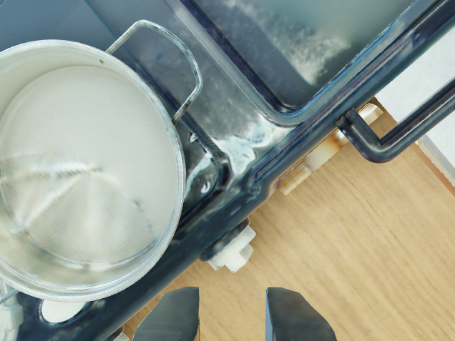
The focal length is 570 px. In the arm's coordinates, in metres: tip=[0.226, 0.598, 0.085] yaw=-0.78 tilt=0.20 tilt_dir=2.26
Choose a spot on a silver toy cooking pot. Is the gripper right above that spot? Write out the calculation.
Silver toy cooking pot: pixel (109, 156)
Where the gripper would land: (271, 245)
Offset right in the image ≈ -0.063 m
Offset up in the image ≈ 0.051 m
Image right, in the arm's axes = (cos(yaw), sin(yaw)) = (cos(-0.78), sin(-0.78)) = (0.711, -0.703)
Image up, in the arm's axes = (-sin(yaw), cos(yaw)) = (0.703, 0.711)
Move = offset right × image right + offset up × image up = -0.063 × (0.711, -0.703) + 0.051 × (0.703, 0.711) = (-0.009, 0.081) m
Target = tip + move = (0.226, 0.598) + (-0.009, 0.081) = (0.217, 0.679) m
Length of the move = √((-0.009)² + 0.081²) = 0.081 m
Lined up (within 0.02 m)? 0.081 ≥ 0.02, so no
